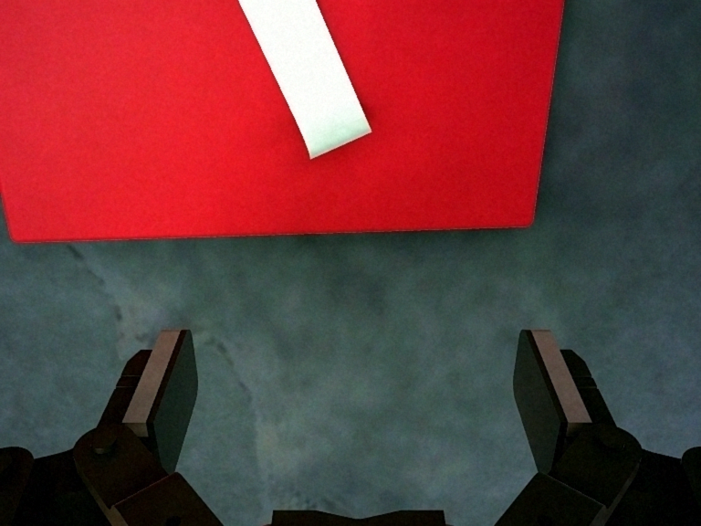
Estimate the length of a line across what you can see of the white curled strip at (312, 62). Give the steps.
True span ≈ 1.8 cm
Endpoints: (276, 79), (337, 51)
Apparent span = √((337 − 276)² + (79 − 51)²) = 67 px
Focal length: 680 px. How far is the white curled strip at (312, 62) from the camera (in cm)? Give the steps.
Depth = focal length × true span ÷ apparent span = 680 × 1.8 ÷ 67 = 18.3 cm
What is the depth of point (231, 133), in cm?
19.0
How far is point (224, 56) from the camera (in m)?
0.18
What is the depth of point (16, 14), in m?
0.17
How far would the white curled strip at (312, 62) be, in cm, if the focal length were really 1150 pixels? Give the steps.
Depth = focal length × true span ÷ apparent span = 1150 × 1.8 ÷ 67 = 30.9 cm
